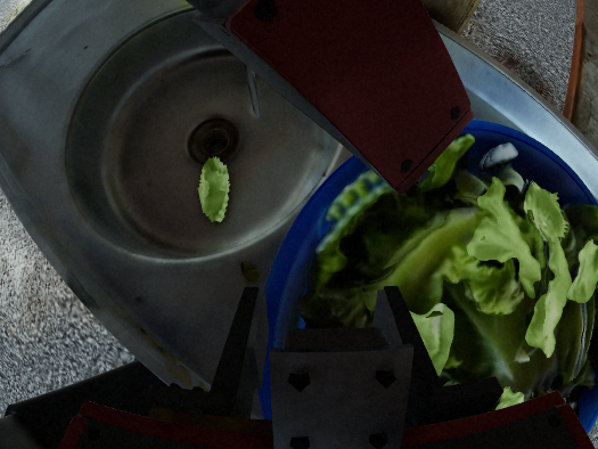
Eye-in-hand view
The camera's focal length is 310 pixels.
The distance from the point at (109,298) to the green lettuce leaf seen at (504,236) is 36.4 centimeters.
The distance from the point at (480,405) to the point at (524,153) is 20.3 centimeters.
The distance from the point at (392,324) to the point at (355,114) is 8.1 centimeters.
